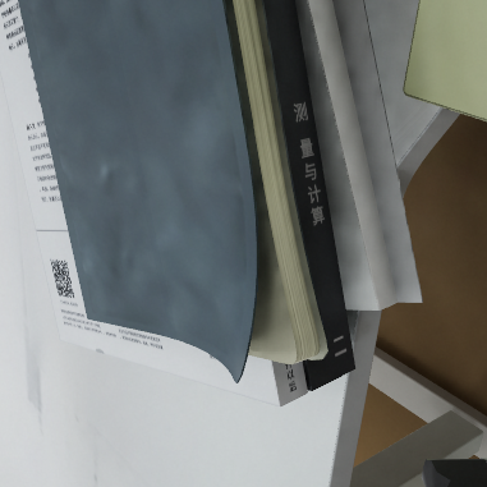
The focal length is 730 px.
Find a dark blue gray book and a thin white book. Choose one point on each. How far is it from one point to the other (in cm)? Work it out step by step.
Dark blue gray book: at (137, 201), depth ≈ 28.6 cm
Thin white book: at (382, 253), depth ≈ 27.3 cm
Offset across the image ≈ 9.4 cm
Depth offset = 28.6 − 27.3 = 1.3 cm
Distance = √(offset across the image² + depth offset²) = √(9.4² + 1.3²) = 9.5 cm
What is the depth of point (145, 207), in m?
0.28
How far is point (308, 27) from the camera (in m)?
0.27
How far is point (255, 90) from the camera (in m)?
0.22
